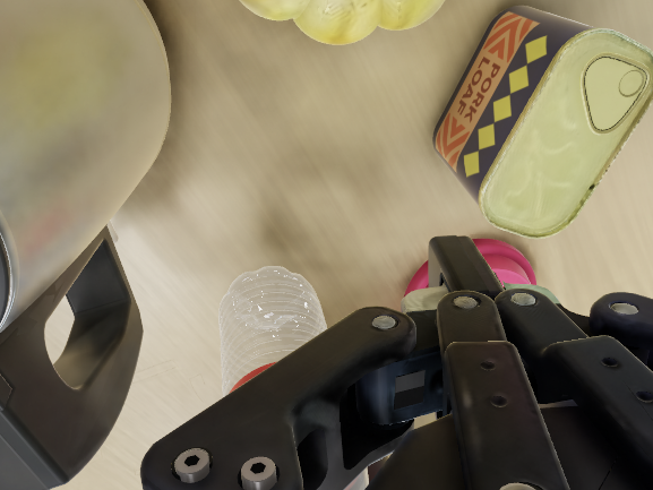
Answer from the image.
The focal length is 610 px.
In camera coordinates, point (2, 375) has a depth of 176 millimeters.
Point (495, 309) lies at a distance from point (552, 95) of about 183 millimeters.
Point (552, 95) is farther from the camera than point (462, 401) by 183 millimeters.
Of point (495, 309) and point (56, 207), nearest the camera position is point (495, 309).
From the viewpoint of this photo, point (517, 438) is 80 millimeters away.
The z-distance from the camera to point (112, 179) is 215 millimeters.
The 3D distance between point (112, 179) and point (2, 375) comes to 74 millimeters.
